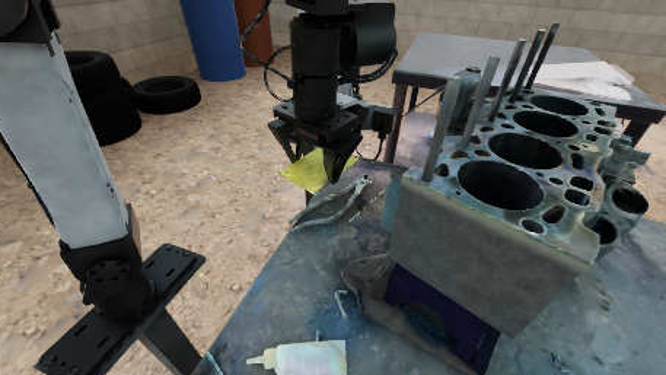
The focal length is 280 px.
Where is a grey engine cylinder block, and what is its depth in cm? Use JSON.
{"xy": [519, 187], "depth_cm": 28.9}
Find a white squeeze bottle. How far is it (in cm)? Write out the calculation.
Location: (315, 362)
Edge pixels: (274, 361), (345, 361)
Size in the image = 345 - 274 = 71 px
Physical size ≈ 9.0 cm
Distance = focal length × physical size / size in the image = 280 × 9.0 / 71 = 35.5 cm
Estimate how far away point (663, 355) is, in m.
0.384
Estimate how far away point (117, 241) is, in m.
0.309
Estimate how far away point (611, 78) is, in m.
1.239
